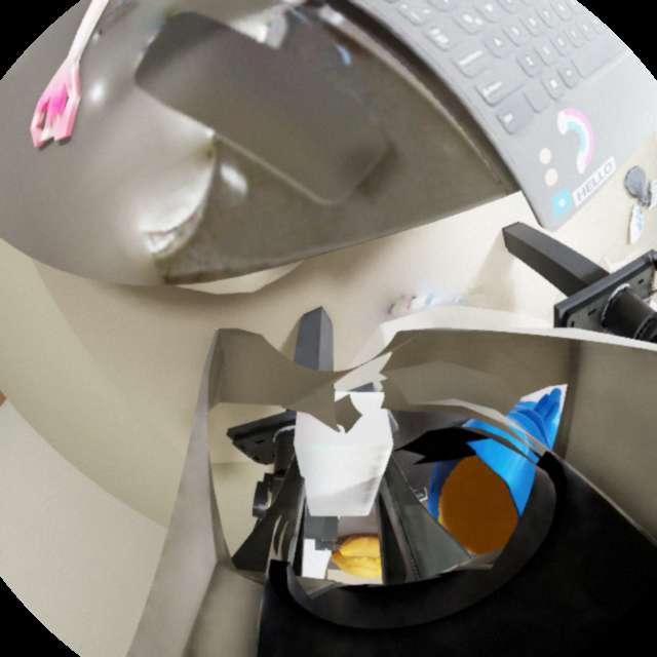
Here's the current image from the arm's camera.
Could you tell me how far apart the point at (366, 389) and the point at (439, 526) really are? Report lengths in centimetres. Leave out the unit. 25.1
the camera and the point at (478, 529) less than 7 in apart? Nope
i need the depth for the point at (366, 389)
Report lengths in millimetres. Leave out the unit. 315
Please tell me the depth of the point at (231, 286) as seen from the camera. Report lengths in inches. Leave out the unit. 19.2
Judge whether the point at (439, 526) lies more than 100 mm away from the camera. Nope
